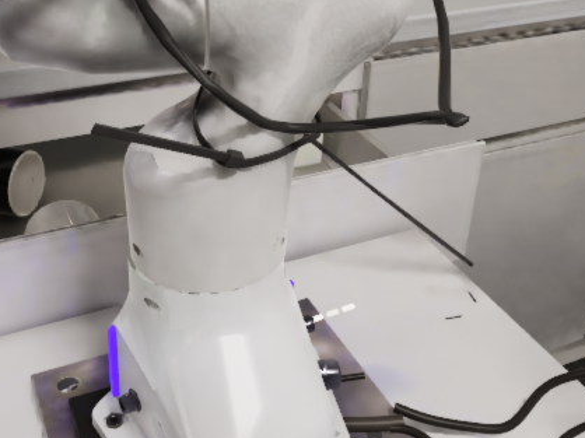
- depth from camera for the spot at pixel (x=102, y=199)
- approx. 1007 millimetres
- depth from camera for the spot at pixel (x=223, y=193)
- approx. 480 millimetres
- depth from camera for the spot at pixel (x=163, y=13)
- approx. 413 millimetres
